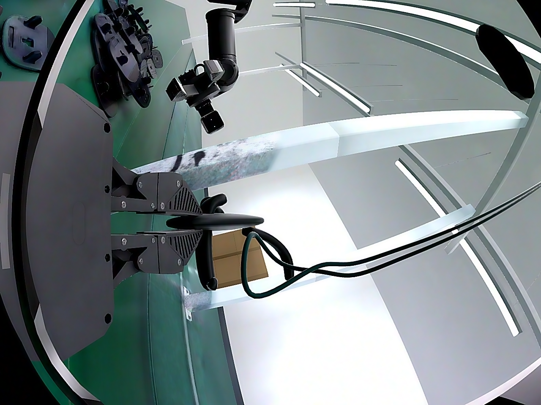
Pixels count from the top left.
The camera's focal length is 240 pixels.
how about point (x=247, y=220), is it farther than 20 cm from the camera yes
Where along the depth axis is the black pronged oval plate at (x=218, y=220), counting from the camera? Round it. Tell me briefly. The black pronged oval plate at (x=218, y=220) sits about 21 cm away.
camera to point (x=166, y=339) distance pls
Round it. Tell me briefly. Depth: 43 cm.
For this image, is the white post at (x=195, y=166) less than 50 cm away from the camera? yes
